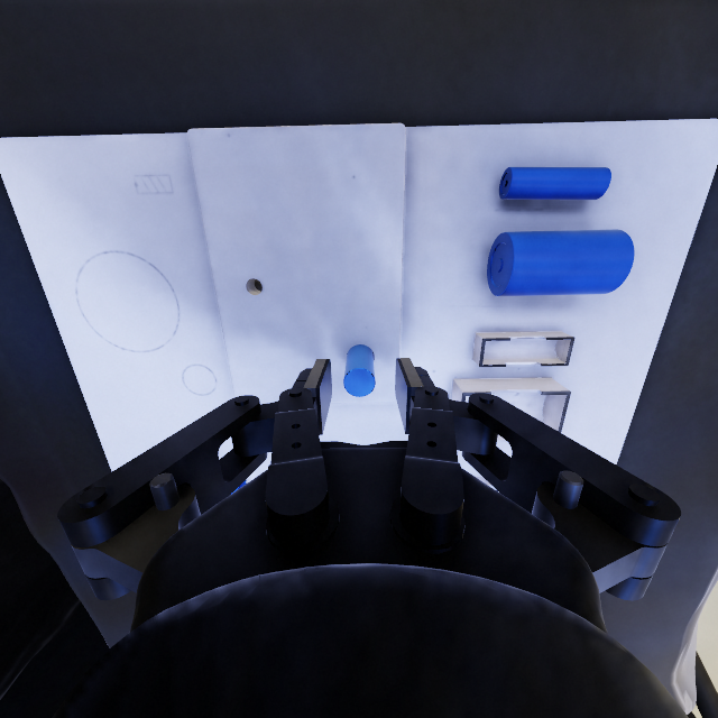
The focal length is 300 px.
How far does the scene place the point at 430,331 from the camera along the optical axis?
0.194m

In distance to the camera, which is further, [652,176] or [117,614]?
[117,614]

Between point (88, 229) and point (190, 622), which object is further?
point (88, 229)

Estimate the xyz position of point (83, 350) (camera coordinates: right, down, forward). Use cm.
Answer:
(-18.1, -0.6, 20.0)

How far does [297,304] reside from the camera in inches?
6.88

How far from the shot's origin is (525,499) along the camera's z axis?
0.293ft

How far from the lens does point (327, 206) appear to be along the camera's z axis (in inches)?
6.18

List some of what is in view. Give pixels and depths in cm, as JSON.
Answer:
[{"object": "large blue cylinder", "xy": [580, 259], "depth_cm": 14.7}, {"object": "blue peg", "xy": [361, 357], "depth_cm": 16.5}, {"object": "thin blue rod", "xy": [516, 182], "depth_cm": 15.1}]

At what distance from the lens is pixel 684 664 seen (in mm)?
354

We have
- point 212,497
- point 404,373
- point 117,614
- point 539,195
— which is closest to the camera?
point 212,497

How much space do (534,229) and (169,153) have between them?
0.665 feet

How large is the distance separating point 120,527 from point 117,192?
18.2 cm

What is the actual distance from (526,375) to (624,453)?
0.372 feet

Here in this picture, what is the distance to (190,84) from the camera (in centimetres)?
15.6

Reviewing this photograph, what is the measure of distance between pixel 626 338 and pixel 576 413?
5.8 centimetres

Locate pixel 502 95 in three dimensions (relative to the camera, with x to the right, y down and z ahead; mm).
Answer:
(74, -135, 157)

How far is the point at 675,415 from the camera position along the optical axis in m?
0.221

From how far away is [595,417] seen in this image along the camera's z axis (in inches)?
8.44
